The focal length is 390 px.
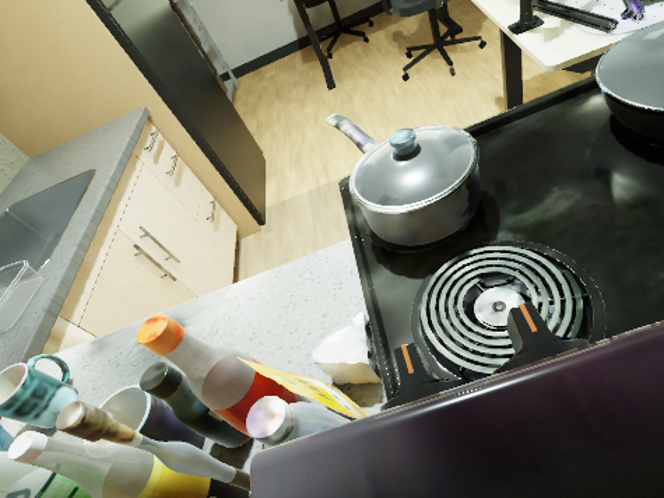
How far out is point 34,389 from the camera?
683 mm

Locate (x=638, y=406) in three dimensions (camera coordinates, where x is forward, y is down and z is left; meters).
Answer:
(0.114, 0.052, -0.101)

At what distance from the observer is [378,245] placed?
624 millimetres

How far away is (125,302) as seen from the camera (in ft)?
4.243

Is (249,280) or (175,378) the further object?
(249,280)

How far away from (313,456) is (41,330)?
1.068m

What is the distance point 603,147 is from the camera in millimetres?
568

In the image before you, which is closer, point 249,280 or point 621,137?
point 621,137

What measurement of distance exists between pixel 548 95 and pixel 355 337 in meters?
0.562

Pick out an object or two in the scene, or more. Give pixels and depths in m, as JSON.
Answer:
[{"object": "saucepan", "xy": [435, 221], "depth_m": 0.524}, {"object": "bottle", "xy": [81, 417], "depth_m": 0.294}]

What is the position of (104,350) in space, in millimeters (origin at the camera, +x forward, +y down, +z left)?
(812, 203, 443)

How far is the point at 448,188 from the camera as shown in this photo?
499 mm

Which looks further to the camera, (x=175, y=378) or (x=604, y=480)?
(x=175, y=378)

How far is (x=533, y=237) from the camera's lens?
1.689 ft

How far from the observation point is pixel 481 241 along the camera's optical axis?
0.547 m

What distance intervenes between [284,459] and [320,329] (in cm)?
47.6

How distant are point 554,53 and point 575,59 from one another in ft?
0.202

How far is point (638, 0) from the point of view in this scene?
3.094 ft
